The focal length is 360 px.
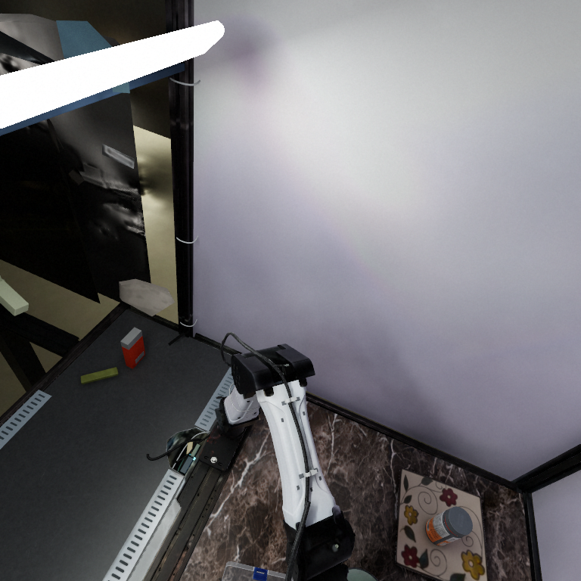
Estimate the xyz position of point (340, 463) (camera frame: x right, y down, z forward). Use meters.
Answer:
(0.125, 0.428, 0.903)

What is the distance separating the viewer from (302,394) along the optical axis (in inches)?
20.19

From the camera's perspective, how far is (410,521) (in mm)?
831

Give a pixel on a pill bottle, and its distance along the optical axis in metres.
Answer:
(442, 535), 0.769 metres

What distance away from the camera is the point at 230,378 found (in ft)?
3.29

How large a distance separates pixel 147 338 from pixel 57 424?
0.29 m

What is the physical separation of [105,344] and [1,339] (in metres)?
0.38

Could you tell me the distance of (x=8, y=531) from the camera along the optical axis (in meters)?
0.69

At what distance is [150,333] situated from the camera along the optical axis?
1.05 m

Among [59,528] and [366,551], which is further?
[366,551]

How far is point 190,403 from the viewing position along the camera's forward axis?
3.056 ft

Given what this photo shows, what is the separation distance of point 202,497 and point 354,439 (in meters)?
0.40

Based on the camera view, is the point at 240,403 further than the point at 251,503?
No

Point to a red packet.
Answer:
(130, 342)

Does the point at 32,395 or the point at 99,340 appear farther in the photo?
the point at 99,340

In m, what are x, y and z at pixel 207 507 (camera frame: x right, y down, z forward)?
(-0.180, 0.470, 0.791)

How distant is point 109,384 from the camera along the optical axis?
92.6cm

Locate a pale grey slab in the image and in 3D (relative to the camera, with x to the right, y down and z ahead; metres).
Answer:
(149, 293), at (-0.401, 0.010, 1.036)

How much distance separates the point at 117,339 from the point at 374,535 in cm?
81.2

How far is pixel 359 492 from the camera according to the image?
86.4 centimetres
